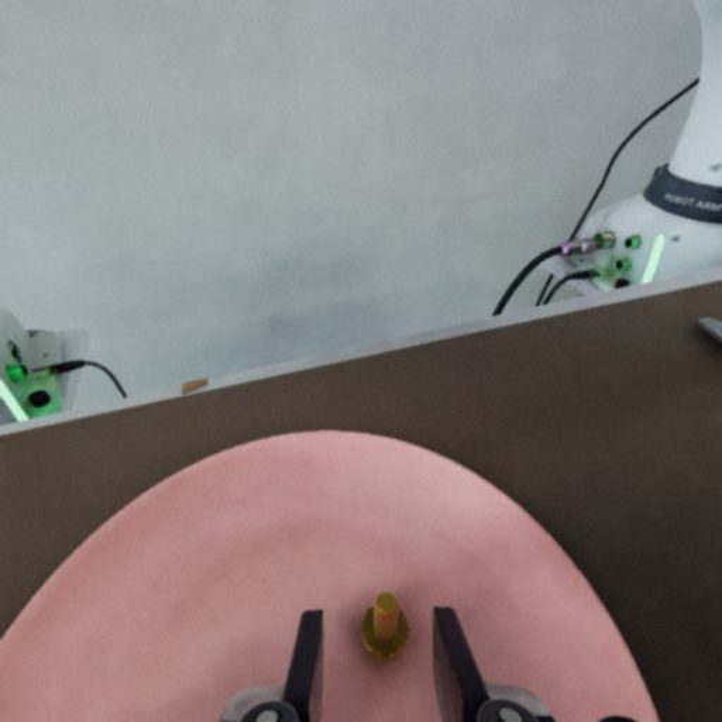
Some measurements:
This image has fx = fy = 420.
- the brass fastener at column 389, row 635 vs the spot at column 165, row 20, which is further away
= spot at column 165, row 20
- Which is closer to where the photo was taken from, the spot at column 584, row 189 or the spot at column 11, row 28?
= spot at column 11, row 28
- How far away does the spot at column 164, row 408 sit from the point where this was shot, in meters? Digits only.
= 0.253
- From where this photo was taken, how far away is the spot at column 66, row 463, in meters? Digits only.
= 0.223
- Would the spot at column 277, row 443 be farther from the viewpoint than the spot at column 45, row 181?
= no
- Find the distance between the brass fastener at column 389, row 635 and the spot at column 164, row 408. Use meters. Digits only.
= 0.181
